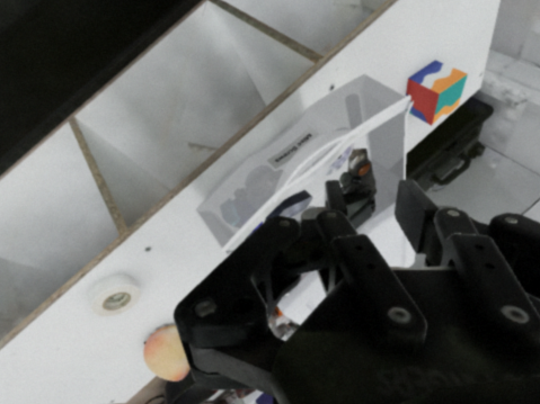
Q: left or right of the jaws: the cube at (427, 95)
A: right
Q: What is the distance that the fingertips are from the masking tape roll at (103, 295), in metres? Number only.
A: 0.333
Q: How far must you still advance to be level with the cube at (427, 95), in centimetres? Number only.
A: 33.3
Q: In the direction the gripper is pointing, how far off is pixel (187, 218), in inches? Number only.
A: 7.2
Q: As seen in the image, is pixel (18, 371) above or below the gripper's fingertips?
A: Below
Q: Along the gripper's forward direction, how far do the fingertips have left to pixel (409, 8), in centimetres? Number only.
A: 30.8
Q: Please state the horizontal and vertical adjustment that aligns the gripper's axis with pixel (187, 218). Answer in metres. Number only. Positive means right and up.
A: -0.171, -0.116
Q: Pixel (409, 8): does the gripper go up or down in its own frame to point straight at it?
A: up
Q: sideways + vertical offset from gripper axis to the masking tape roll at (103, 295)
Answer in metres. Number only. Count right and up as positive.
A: -0.257, -0.178
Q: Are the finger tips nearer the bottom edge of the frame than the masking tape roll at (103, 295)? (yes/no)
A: No
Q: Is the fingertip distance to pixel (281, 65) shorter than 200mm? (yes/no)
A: No
